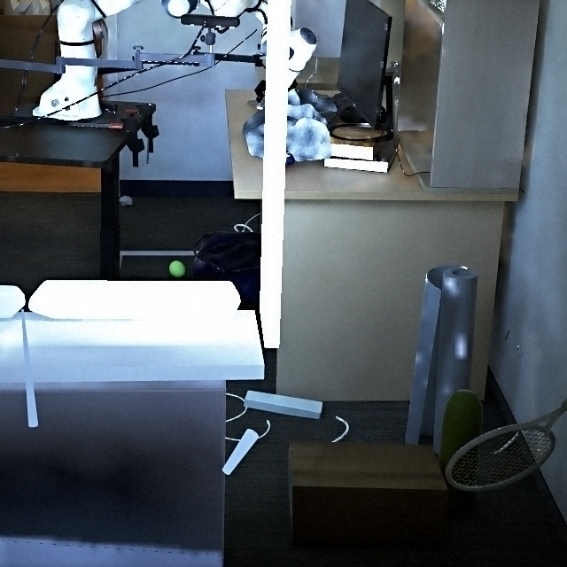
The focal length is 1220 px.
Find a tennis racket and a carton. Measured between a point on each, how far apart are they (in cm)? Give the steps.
Tennis racket: at (550, 415), depth ≈ 295.2 cm
Carton: at (335, 502), depth ≈ 308.4 cm
Difference across the image ≈ 56.7 cm
Depth difference = 308.4 - 295.2 = 13.2 cm
Distance = sqrt(difference across the image^2 + depth difference^2) = sqrt(56.7^2 + 13.2^2) = 58.2 cm
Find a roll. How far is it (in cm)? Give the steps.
Location: (437, 368)
Edge pixels: (416, 356), (472, 363)
Size in the image = sqrt((472 - 416)^2 + (363 - 356)^2) = 56 px
Physical size ≈ 16.1 cm
Distance from the camera = focal length * physical size / size in the image = 1220 * 16.1 / 56 = 350.8 cm
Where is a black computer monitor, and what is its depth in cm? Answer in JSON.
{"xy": [368, 89], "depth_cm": 361.6}
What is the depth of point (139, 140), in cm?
393.2
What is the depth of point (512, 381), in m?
3.74
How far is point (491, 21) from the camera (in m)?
3.35
